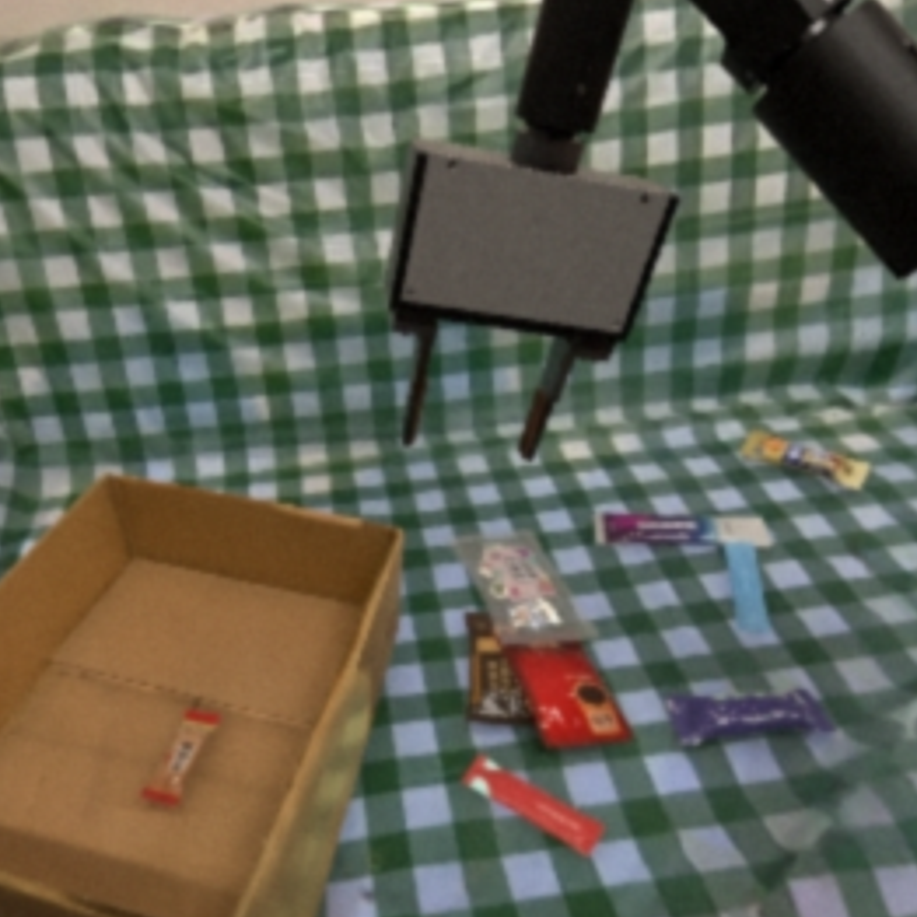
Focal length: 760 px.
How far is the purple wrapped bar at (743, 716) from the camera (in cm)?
54.6
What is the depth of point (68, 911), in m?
0.362
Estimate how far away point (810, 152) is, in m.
0.352
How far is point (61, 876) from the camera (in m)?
0.474
